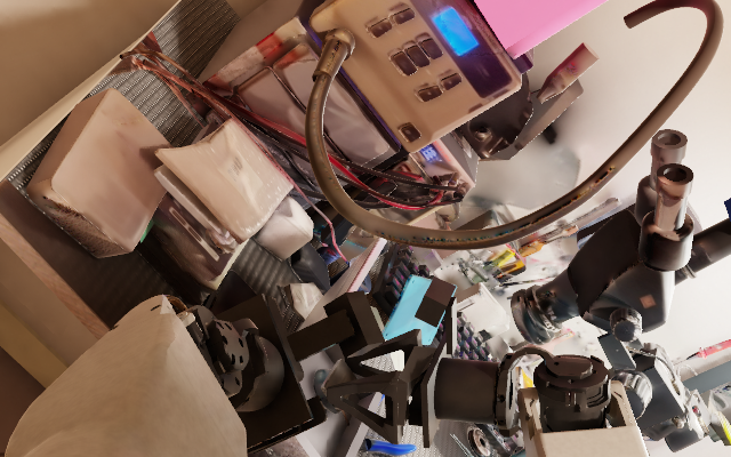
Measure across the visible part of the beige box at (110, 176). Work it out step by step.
Physical size ≈ 10.8 cm
Opposite edges: (58, 132), (154, 213)
Size in pixels = sqrt((154 - 58)^2 + (213 - 132)^2) = 126 px
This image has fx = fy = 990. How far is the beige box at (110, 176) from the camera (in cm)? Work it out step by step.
Distance = focal length * physical size / size in pixels = 990 * 10.8 / 126 = 84.9 cm
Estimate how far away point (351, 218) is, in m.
0.854
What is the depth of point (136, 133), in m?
0.903
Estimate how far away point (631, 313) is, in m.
1.115
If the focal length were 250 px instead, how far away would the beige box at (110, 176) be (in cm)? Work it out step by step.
Distance = focal length * physical size / size in pixels = 250 * 10.8 / 126 = 21.4 cm
